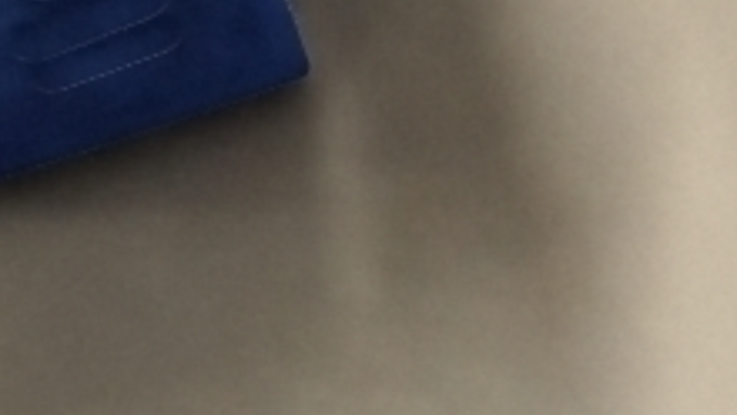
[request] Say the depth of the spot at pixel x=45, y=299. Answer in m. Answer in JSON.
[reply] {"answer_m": 0.591}
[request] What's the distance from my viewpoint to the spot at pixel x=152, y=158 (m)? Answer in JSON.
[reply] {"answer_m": 0.602}
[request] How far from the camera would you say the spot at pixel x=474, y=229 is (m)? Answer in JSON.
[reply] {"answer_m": 0.583}
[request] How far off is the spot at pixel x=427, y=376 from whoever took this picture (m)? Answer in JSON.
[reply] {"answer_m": 0.570}
